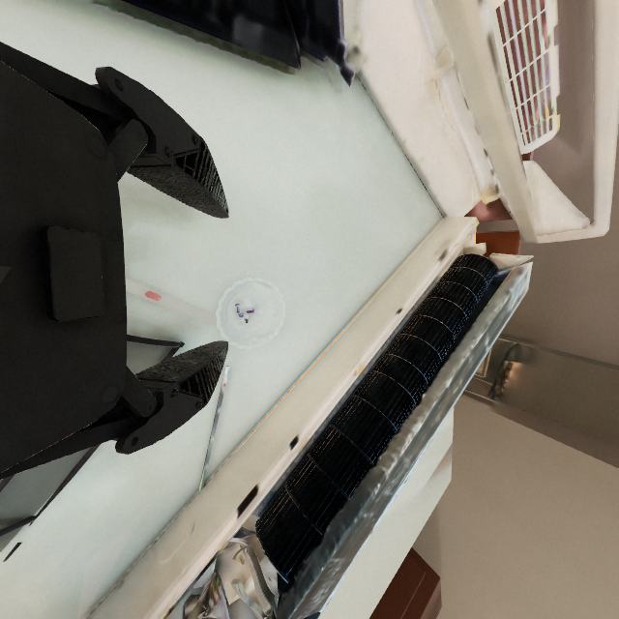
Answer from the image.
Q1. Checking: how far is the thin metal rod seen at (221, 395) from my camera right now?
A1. 28.5 centimetres

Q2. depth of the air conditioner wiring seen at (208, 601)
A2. 25.9 centimetres

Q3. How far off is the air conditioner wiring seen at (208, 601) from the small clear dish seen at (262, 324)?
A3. 31.4 centimetres

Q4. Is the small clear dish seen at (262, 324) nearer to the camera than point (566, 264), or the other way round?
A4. the small clear dish seen at (262, 324)

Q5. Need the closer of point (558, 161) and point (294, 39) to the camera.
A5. point (294, 39)

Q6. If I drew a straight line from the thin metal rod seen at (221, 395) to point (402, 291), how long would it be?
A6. 32.9 centimetres

